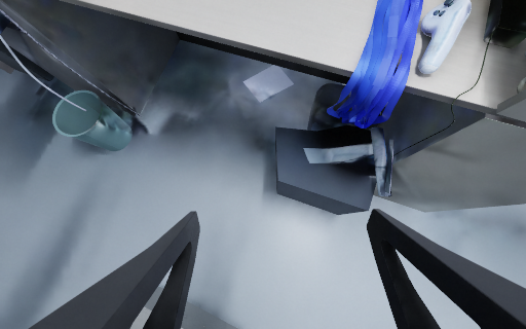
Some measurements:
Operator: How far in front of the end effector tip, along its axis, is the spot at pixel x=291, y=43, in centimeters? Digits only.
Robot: 39.0
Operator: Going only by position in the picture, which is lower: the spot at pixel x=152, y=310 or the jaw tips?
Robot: the spot at pixel x=152, y=310
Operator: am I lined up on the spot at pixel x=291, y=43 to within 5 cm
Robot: no
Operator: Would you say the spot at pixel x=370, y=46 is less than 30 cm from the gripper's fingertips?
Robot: no
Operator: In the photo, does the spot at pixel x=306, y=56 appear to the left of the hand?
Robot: no
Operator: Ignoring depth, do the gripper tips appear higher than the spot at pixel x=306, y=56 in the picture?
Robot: no
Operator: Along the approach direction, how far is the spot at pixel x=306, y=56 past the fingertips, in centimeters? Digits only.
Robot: 36.8
